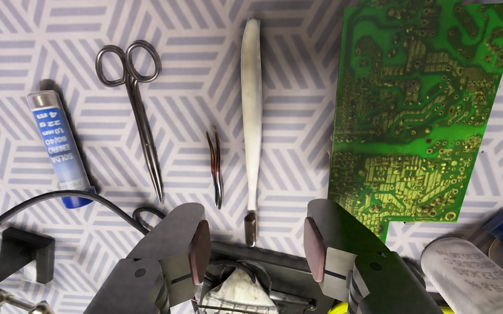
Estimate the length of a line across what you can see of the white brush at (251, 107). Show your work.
True size ~ 19.4 cm
Opposite edges: (250, 17), (254, 245)
Apparent size = sqrt((254 - 250)**2 + (245 - 17)**2) = 228 px
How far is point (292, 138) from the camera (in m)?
0.222
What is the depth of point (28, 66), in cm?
22.0
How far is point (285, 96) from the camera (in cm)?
21.1
